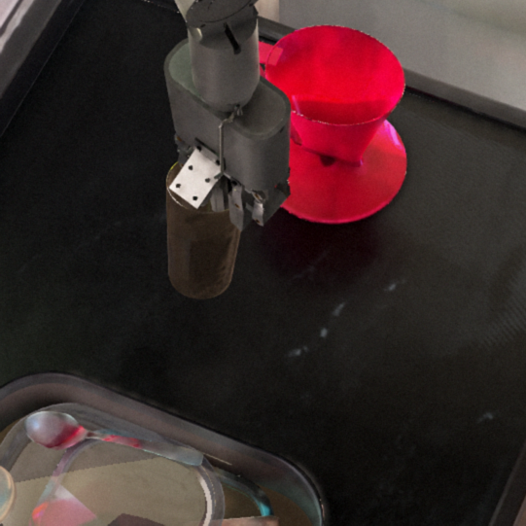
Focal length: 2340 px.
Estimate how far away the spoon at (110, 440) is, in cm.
193.9
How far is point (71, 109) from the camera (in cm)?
206.5
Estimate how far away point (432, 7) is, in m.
2.59
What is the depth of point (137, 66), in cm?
209.1
